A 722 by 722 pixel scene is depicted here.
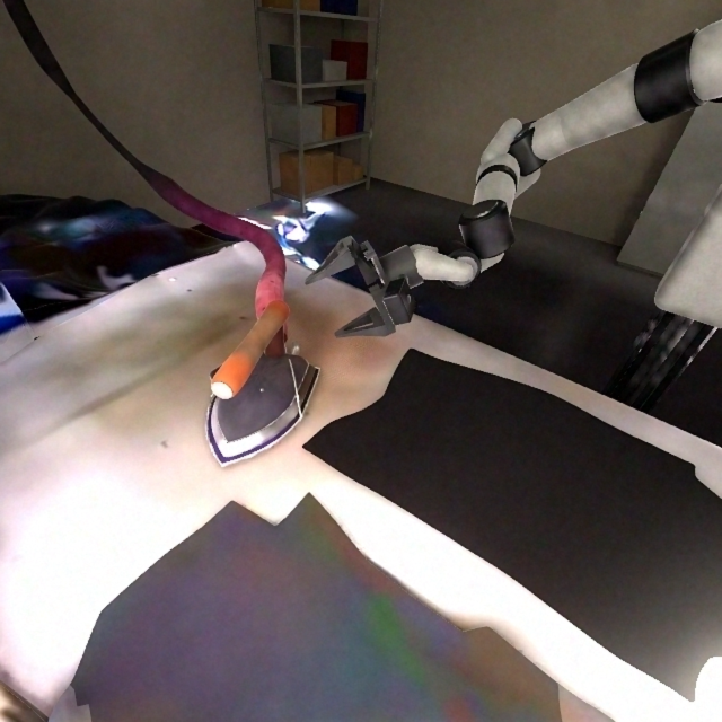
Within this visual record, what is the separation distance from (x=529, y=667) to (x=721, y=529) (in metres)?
0.335

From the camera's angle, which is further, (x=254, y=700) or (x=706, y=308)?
(x=706, y=308)

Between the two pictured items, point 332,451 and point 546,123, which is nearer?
point 332,451

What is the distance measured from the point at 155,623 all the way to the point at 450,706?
0.928 ft

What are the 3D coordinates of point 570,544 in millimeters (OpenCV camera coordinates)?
(255, 224, 479)

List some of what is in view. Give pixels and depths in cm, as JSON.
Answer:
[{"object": "pink iron hose", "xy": [27, 25], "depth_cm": 81.9}, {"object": "dark grey iron", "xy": [254, 401], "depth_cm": 56.1}]

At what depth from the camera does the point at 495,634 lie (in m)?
0.402

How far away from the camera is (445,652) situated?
0.388 metres

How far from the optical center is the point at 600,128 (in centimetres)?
59.2

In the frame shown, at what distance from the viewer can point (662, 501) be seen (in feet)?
1.748

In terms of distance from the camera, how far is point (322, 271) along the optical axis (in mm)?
518

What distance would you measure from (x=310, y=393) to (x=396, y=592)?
320mm

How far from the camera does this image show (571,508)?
51.6 centimetres

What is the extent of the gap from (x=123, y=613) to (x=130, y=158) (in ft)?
2.849

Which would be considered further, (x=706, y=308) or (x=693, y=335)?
(x=693, y=335)

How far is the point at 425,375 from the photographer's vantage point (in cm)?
69.9

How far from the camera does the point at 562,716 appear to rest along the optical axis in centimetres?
35.3

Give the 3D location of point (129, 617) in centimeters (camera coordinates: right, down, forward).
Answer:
(-22.7, 25.1, 38.4)
